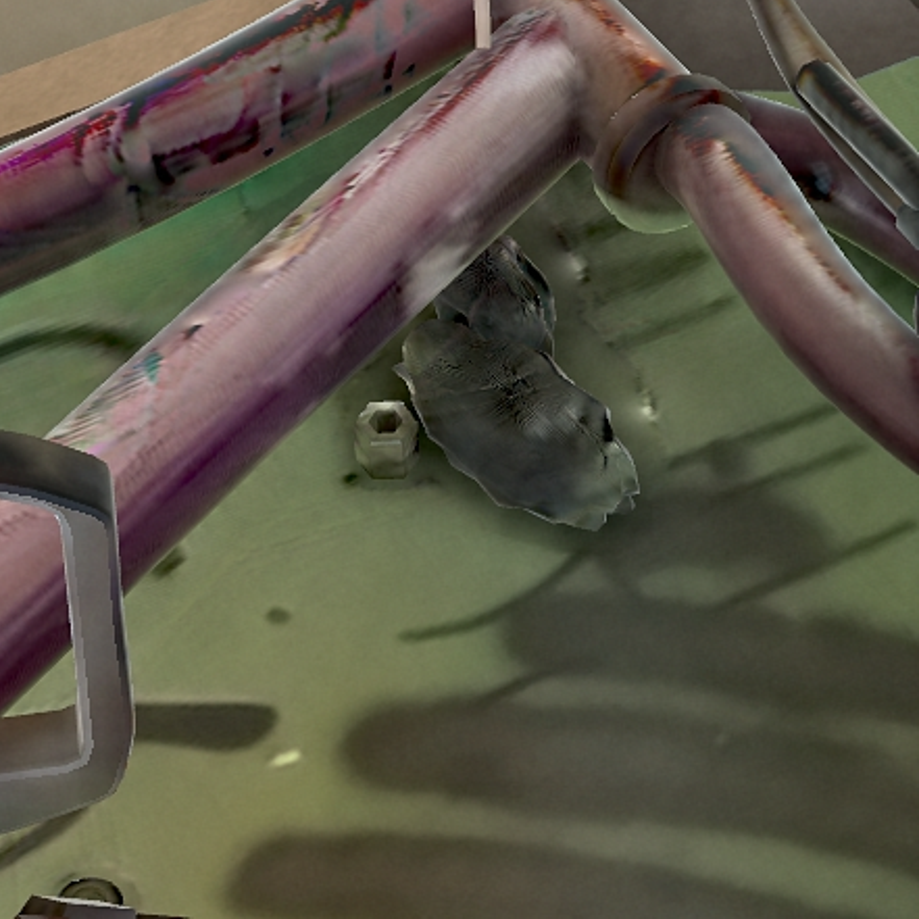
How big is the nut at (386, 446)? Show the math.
Real span ≈ 2.1 cm
Endpoints: (386, 402), (386, 479)
Span in the image = 479 − 402 = 77 px
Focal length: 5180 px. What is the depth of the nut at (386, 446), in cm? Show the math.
Depth = focal length × real span / span in the image = 5180 × 2.1 / 77 = 141.3 cm
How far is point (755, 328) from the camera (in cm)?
145.4
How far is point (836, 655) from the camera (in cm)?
136.9
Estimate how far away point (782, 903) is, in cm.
131.3
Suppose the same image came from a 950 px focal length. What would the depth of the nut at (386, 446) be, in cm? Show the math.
Depth = focal length × real span / span in the image = 950 × 2.1 / 77 = 25.9 cm
